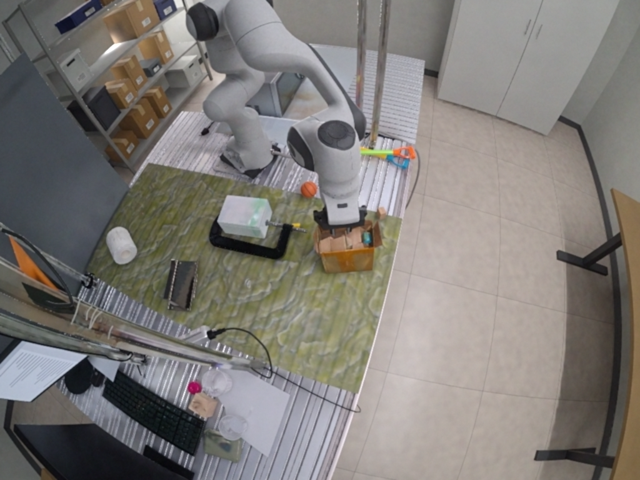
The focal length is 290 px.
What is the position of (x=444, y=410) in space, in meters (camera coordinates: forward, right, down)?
(1.332, 0.690, 0.946)

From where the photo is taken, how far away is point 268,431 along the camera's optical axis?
0.732 meters

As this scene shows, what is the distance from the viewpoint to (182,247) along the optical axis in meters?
1.020

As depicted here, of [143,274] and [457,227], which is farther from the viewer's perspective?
[457,227]

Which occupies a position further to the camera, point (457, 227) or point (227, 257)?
point (457, 227)

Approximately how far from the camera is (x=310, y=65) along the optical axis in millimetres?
531

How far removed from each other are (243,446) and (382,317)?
1.077 meters

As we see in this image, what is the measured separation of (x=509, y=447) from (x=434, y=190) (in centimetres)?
178.8

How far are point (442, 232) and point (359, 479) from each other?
1579 mm

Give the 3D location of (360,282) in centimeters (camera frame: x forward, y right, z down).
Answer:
(92.7, 13.1, 13.7)

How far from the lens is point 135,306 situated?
92.4 centimetres

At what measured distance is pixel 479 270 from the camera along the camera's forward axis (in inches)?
66.16

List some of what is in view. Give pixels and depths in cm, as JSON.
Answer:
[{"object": "cardboard box", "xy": [335, 264], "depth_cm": 89.3}, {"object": "clear plastic cup", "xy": [217, 381], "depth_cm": 80.0}, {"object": "black keyboard", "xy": [163, 417], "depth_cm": 73.2}, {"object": "green bag", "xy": [215, 440], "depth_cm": 69.9}, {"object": "silver metal holder", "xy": [180, 275], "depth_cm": 96.7}]

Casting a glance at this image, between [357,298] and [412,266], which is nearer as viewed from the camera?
[357,298]

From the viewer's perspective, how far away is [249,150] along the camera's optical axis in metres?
1.029

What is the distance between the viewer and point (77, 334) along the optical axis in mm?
186

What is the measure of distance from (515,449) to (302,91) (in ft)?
8.133

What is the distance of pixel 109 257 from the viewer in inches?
40.17
